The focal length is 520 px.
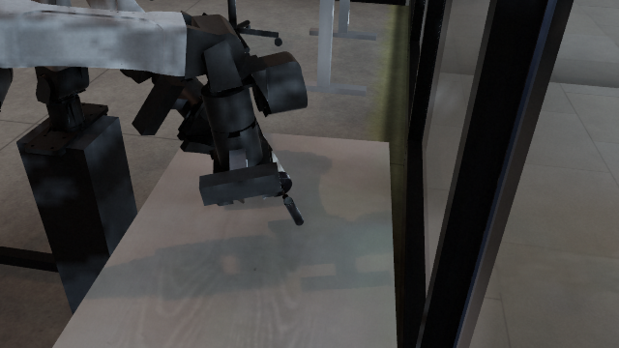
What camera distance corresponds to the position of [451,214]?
2.631 feet

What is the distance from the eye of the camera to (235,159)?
0.615 metres

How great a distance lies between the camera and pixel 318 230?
2.595 ft

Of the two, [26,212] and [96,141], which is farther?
[26,212]

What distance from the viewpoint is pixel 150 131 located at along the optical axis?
0.729 meters

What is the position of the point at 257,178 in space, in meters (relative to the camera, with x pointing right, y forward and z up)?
(-0.058, 0.577, -0.005)

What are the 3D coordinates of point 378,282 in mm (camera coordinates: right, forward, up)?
(94, 701, -148)

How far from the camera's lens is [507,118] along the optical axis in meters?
0.702

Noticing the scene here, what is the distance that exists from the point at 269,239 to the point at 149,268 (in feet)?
0.573

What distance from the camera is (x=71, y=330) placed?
621 millimetres

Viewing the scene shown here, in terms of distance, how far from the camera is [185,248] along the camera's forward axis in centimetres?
74.8

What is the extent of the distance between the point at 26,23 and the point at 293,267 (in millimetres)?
435

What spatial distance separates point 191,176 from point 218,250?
0.678ft

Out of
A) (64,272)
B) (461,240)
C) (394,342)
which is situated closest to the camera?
(394,342)

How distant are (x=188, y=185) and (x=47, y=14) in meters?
0.423

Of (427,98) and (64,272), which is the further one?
(427,98)

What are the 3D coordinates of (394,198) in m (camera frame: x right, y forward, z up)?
(0.350, 2.131, -0.102)

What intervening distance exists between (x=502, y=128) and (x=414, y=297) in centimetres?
87.7

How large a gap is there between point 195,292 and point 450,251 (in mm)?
414

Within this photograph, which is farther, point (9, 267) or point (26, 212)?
point (26, 212)

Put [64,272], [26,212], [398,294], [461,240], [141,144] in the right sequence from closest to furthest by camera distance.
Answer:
1. [461,240]
2. [64,272]
3. [398,294]
4. [26,212]
5. [141,144]

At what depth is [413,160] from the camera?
2110mm

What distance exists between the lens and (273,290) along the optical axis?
0.684 metres
